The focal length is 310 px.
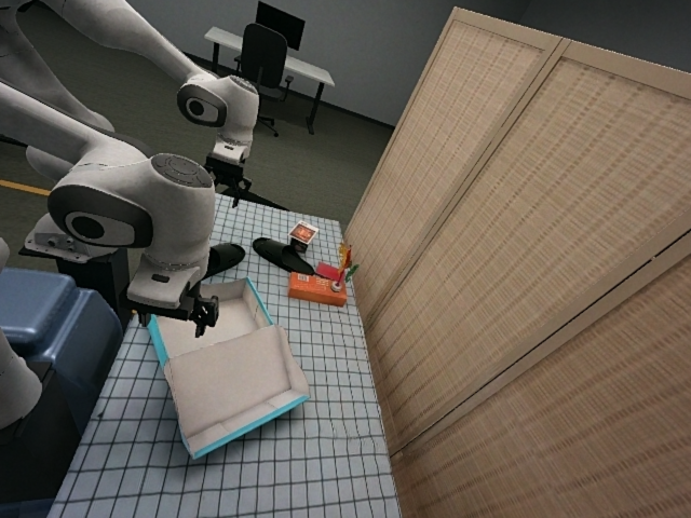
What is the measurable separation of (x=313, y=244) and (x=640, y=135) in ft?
3.559

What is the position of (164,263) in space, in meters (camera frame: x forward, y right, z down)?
(0.435, -0.252, 0.007)

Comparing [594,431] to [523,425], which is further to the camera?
[523,425]

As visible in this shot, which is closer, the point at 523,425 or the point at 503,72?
the point at 523,425

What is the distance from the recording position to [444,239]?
0.992 m

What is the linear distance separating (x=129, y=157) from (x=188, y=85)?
38.6 centimetres

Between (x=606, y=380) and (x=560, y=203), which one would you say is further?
(x=560, y=203)

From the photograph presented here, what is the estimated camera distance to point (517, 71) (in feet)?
2.633

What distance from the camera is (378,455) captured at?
82.1cm

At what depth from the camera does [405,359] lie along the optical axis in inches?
44.07

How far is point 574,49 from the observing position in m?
0.678

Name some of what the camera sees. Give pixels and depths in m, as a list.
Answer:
- orange box (307, 288): 1.112 m
- white-edged picture card (302, 234): 1.275 m
- black slide sandal (285, 258): 1.247 m

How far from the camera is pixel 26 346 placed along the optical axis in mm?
726

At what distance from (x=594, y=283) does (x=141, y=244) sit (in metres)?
0.783

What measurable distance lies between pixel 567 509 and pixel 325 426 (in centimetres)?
54.9

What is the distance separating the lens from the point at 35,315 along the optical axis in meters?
0.749

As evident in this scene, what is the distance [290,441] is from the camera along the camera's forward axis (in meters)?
0.772

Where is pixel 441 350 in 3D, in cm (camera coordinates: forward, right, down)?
(97.6, 29.8, 28.5)
